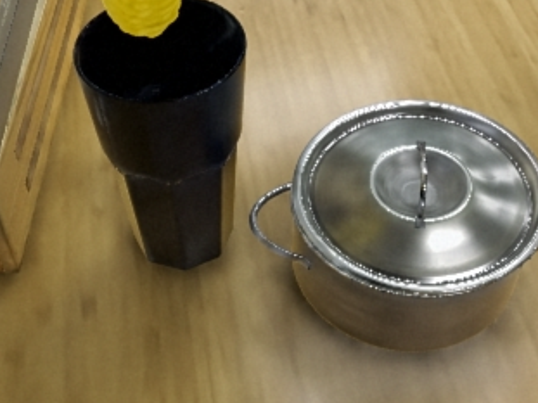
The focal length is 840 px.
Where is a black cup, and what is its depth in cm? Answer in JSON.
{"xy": [194, 132], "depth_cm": 36.5}
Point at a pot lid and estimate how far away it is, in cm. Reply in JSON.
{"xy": [405, 182], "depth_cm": 41.2}
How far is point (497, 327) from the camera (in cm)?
42.1
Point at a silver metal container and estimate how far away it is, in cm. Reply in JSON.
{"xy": [412, 319], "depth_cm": 38.1}
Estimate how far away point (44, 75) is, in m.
0.502
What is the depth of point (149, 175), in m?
0.385
